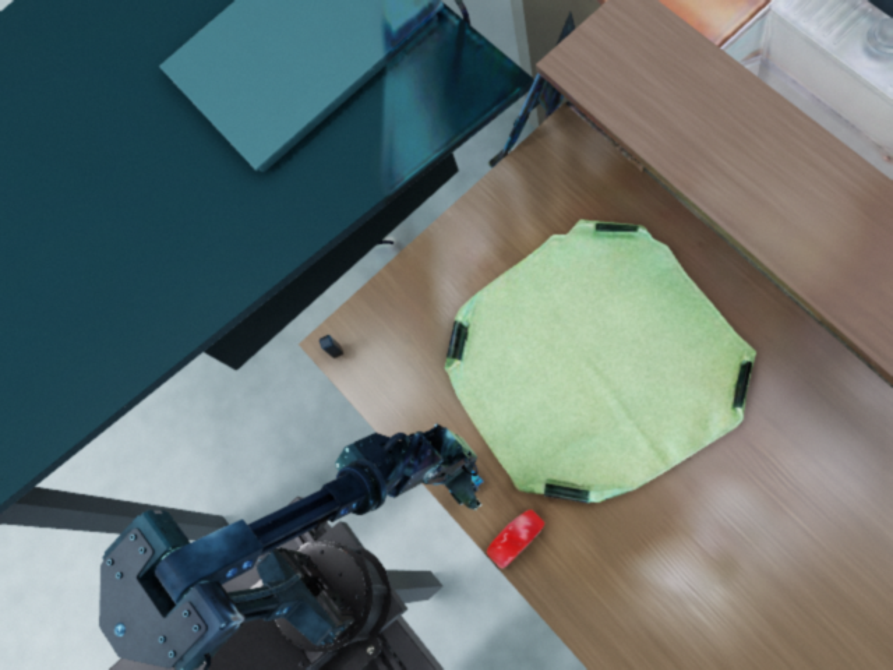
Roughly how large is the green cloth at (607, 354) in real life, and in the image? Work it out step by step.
Physical size ≈ 31.0 cm
Edge pixels: (483, 437), (702, 292)
Apparent size = √((702 - 483)² + (437 - 292)²) = 263 px
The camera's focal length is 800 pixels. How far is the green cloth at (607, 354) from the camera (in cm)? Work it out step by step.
Depth = focal length · physical size / apparent size = 800 · 31.0 / 263 = 94.3 cm
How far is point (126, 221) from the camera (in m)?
1.106
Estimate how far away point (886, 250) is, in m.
0.796
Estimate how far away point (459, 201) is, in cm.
103.6
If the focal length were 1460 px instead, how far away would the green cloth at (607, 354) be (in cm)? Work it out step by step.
Depth = focal length · physical size / apparent size = 1460 · 31.0 / 263 = 172.1 cm
